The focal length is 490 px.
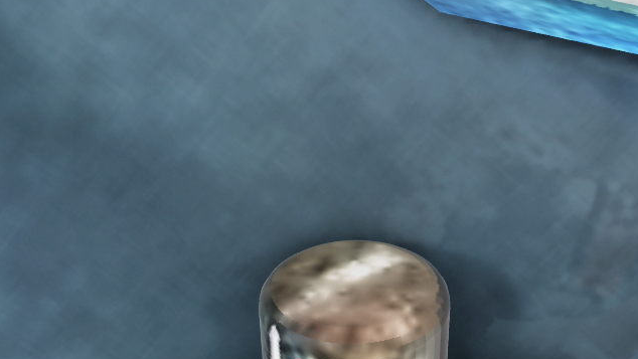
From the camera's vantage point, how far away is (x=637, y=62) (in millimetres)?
126

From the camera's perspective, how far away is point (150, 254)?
16.2 cm

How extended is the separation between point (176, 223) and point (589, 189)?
4.95 inches

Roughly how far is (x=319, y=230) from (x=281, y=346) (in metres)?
0.045

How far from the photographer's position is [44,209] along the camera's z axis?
159 mm

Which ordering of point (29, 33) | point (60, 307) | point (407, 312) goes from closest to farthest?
point (407, 312)
point (29, 33)
point (60, 307)

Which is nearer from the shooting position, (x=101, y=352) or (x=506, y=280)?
(x=506, y=280)

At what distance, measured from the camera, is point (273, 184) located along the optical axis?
149 millimetres

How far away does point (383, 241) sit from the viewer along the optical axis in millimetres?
153

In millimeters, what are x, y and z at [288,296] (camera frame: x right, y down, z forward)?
(-7, 28, 123)

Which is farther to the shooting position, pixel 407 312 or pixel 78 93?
pixel 78 93

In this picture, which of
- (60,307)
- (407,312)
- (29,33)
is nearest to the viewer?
(407,312)

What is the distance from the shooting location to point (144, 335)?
0.567 feet

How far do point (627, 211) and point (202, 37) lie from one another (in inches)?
5.30

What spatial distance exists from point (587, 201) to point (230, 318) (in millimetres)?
119

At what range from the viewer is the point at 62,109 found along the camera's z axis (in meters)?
0.147

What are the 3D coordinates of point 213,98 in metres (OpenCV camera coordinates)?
(-0.029, -0.023, 0.141)

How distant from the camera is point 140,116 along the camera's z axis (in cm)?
14.5

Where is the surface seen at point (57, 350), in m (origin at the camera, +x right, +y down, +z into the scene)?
(-0.086, 0.057, 0.178)

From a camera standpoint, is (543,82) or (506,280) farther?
(506,280)

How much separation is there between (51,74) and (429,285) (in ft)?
0.388

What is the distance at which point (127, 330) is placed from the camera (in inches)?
6.80

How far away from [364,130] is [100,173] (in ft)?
0.262
